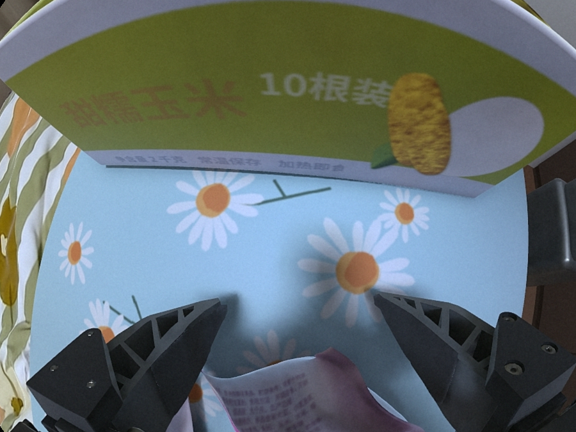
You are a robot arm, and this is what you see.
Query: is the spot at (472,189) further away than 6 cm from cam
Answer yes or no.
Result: Yes.
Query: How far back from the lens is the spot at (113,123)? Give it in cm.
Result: About 11.1 cm.
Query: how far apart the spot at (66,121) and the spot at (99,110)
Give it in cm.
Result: About 3.8 cm.
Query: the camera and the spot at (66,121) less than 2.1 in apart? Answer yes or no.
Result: No.
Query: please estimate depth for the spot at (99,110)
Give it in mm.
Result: About 99 mm.
